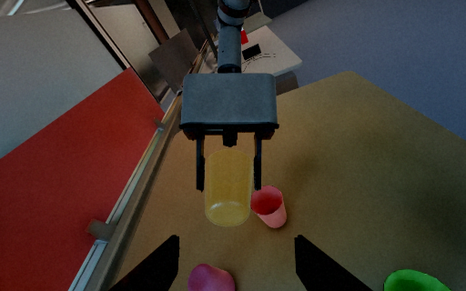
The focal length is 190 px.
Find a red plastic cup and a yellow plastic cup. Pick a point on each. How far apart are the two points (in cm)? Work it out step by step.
Red plastic cup: pixel (272, 205), depth ≈ 47.4 cm
Yellow plastic cup: pixel (238, 165), depth ≈ 24.9 cm
Difference in the image plane ≈ 15.4 cm
Depth difference = 47.4 - 24.9 = 22.5 cm
Straight-line distance = sqrt(difference in the image plane^2 + depth difference^2) = sqrt(15.4^2 + 22.5^2) = 27.3 cm
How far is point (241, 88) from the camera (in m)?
0.289
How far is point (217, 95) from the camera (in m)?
0.286
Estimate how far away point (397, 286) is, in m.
0.270
